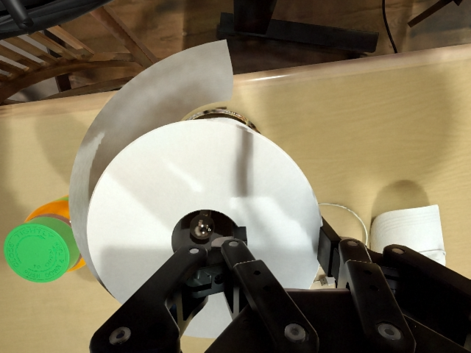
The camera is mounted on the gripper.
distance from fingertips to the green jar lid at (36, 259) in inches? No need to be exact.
10 in from the fingertips.
